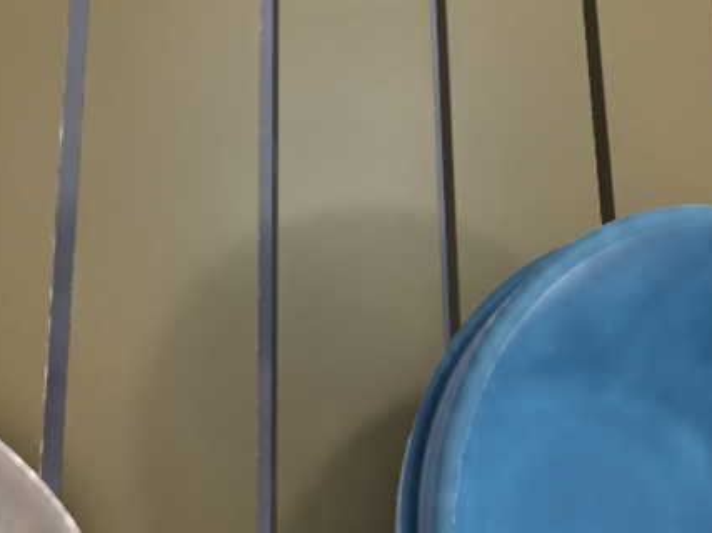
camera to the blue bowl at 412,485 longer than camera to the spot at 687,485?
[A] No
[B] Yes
A
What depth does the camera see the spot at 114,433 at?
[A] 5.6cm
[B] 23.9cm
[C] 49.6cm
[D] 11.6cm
B
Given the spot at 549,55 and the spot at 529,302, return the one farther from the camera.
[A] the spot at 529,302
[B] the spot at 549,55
B
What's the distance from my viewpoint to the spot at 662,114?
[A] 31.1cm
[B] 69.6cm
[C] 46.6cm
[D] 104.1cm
A
